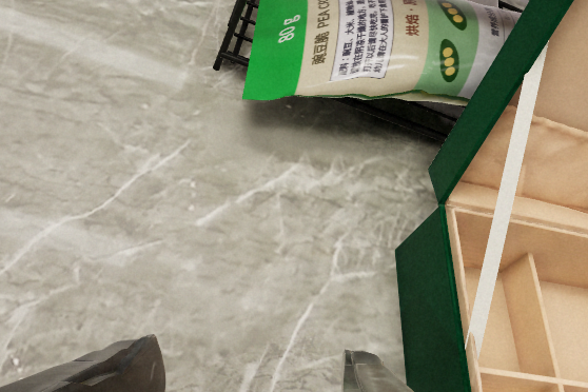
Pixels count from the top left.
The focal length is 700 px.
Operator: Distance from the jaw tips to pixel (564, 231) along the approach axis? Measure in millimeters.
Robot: ~235 millimeters
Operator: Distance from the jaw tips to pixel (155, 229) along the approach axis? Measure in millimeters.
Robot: ~217 millimeters
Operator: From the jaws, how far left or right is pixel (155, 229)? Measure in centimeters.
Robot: Left by 8.1 centimeters
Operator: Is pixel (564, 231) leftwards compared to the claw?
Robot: No
